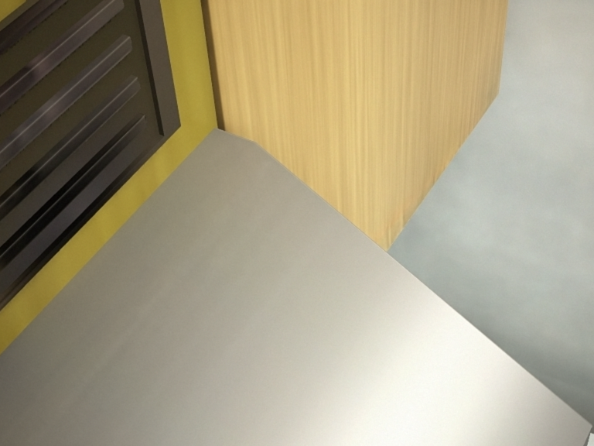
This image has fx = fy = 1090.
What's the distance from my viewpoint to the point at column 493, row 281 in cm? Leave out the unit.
141.1
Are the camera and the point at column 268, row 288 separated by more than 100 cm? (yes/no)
no
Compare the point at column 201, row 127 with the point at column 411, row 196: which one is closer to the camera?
point at column 201, row 127
